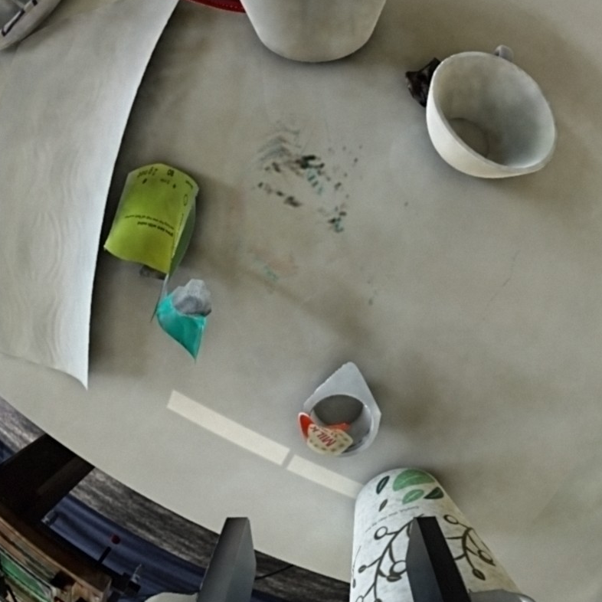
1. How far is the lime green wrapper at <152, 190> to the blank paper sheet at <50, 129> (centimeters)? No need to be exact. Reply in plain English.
The distance of the lime green wrapper at <152, 190> from the blank paper sheet at <50, 129> is about 12 centimeters.
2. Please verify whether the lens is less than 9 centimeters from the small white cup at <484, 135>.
No
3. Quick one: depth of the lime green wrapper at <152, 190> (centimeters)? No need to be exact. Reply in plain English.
The estimated depth of the lime green wrapper at <152, 190> from the camera is 17 centimeters.
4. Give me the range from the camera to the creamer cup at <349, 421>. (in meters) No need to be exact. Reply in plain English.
The creamer cup at <349, 421> is at a depth of 0.19 meters.
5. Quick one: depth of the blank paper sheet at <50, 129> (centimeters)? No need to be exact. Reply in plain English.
From the lens, the blank paper sheet at <50, 129> is about 18 centimeters away.
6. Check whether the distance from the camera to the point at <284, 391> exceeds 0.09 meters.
Yes
